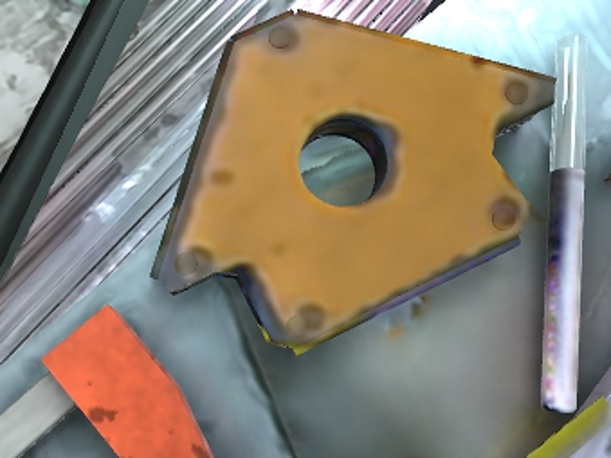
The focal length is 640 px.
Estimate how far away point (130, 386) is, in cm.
20.0
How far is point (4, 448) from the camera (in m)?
0.206
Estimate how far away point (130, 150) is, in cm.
108.5
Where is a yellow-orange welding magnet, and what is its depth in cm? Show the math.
Position in the image: (282, 246)
Edges: (192, 143), (519, 246)
Apparent size = sqrt((519 - 192)^2 + (246 - 143)^2) = 343 px
Physical size: about 11.0 cm
Distance = focal length * physical size / apparent size = 640 * 11.0 / 343 = 20.5 cm
